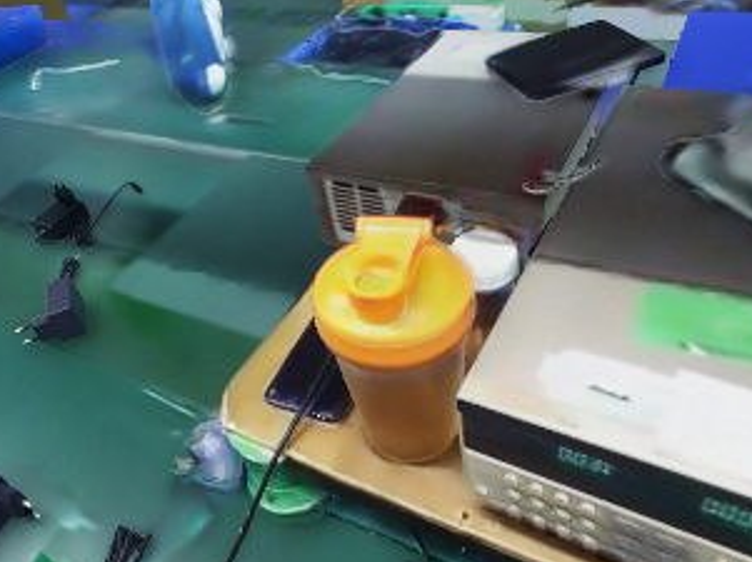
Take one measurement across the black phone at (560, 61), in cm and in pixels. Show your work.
True span ≈ 14.2 cm
Edges: (502, 79), (639, 39)
Apparent span = √((639 − 502)² + (79 − 39)²) = 143 px
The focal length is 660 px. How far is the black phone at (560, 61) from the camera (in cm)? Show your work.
Distance from the camera = focal length × true span ÷ apparent span = 660 × 14.2 ÷ 143 = 65.5 cm
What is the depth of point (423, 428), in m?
0.420
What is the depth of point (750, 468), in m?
0.292
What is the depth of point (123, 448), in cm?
59.6
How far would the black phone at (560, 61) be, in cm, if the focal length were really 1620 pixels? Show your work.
Distance from the camera = focal length × true span ÷ apparent span = 1620 × 14.2 ÷ 143 = 160.9 cm
